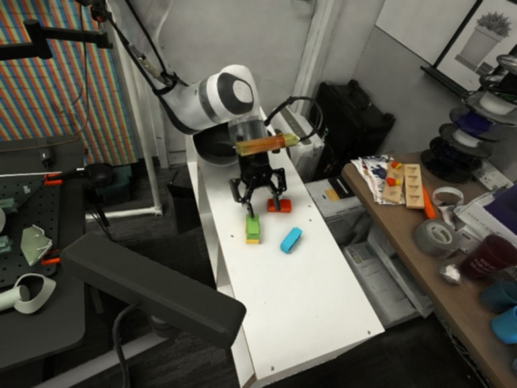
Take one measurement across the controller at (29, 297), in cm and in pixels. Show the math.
Physical size: about 6.7 cm
Edges: (16, 282), (38, 308)
Size in pixels = sqrt((38 - 16)^2 + (308 - 282)^2) = 34 px
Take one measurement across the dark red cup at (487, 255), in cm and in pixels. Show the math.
Physical size: about 9.2 cm
Edges: (483, 240), (492, 272)
Size in pixels = sqrt((492 - 483)^2 + (272 - 240)^2) = 33 px
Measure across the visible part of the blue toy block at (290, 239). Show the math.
Physical size: about 7.0 cm
Edges: (282, 250), (299, 229)
Size in pixels = sqrt((299 - 282)^2 + (250 - 229)^2) = 27 px
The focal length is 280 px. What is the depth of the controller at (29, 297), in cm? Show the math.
Distance = focal length * physical size / size in pixels = 280 * 6.7 / 34 = 55.2 cm
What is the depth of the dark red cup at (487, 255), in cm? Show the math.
Distance = focal length * physical size / size in pixels = 280 * 9.2 / 33 = 78.1 cm
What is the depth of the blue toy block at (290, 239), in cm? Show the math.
Distance = focal length * physical size / size in pixels = 280 * 7.0 / 27 = 72.6 cm
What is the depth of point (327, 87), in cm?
170.1
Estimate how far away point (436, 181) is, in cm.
107.2
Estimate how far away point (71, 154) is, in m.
0.780
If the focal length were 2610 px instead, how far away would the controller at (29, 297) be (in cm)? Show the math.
Distance = focal length * physical size / size in pixels = 2610 * 6.7 / 34 = 514.3 cm
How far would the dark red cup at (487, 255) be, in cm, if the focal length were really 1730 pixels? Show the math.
Distance = focal length * physical size / size in pixels = 1730 * 9.2 / 33 = 482.3 cm
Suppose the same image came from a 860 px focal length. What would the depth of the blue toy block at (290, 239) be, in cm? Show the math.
Distance = focal length * physical size / size in pixels = 860 * 7.0 / 27 = 223.0 cm
